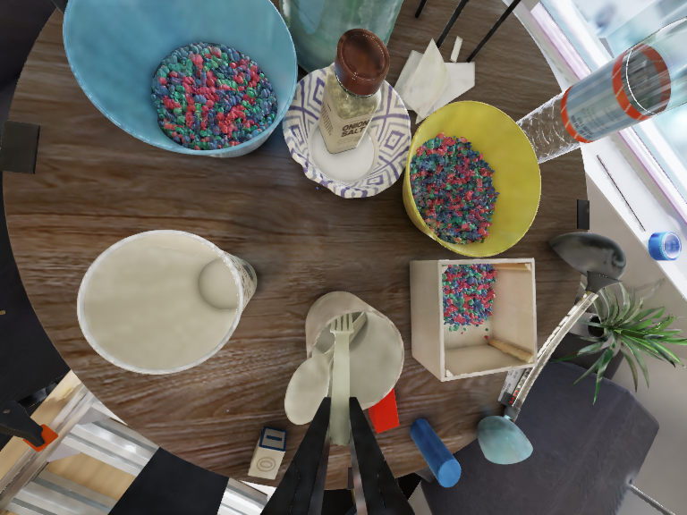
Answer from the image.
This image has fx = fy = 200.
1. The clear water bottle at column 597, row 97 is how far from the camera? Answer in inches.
7.3 in, roughly.
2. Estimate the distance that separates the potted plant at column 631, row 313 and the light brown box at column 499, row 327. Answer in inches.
Roughly 38.2 in.
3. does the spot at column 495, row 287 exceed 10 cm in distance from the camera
Yes
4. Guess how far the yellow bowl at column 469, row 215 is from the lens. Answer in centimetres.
Maybe 26.8 cm.
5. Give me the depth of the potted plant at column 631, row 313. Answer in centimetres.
Depth: 75.4 cm.
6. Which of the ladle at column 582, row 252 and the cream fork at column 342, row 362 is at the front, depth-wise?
Should be the cream fork.
